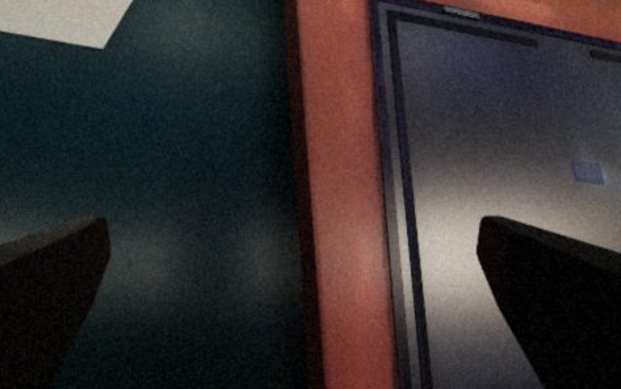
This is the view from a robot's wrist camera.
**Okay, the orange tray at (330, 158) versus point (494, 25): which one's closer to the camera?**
The orange tray at (330, 158)

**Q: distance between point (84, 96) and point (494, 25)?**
23.7 centimeters

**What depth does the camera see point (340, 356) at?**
21.2 centimeters

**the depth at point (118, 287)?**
20.3 centimeters

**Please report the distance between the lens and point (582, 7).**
33.3 centimeters

